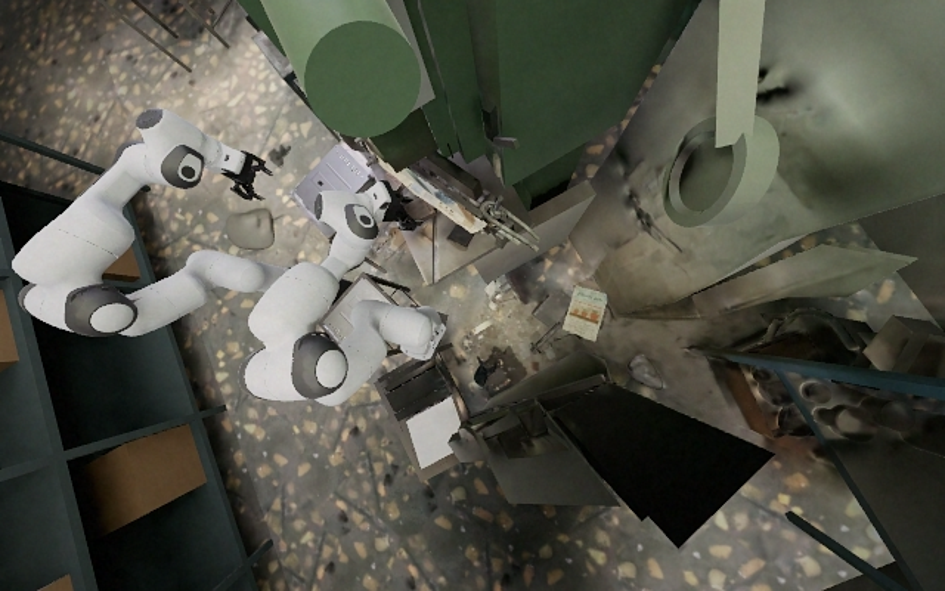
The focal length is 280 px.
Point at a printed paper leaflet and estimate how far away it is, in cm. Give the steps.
Location: (582, 303)
Edge pixels: (578, 335), (593, 290)
Size in the image = sqrt((593 - 578)^2 + (335 - 290)^2) = 47 px
Actual size: about 28.5 cm
Distance = focal length * actual size / size in the image = 280 * 28.5 / 47 = 169.8 cm
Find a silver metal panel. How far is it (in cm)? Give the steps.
Location: (346, 179)
Edge pixels: (307, 206), (354, 159)
Size in the image = sqrt((354 - 307)^2 + (206 - 159)^2) = 66 px
Actual size: about 30.1 cm
Distance = focal length * actual size / size in the image = 280 * 30.1 / 66 = 127.7 cm
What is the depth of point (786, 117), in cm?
56.1
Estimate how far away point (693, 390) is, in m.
1.563
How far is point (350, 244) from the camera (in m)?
0.737
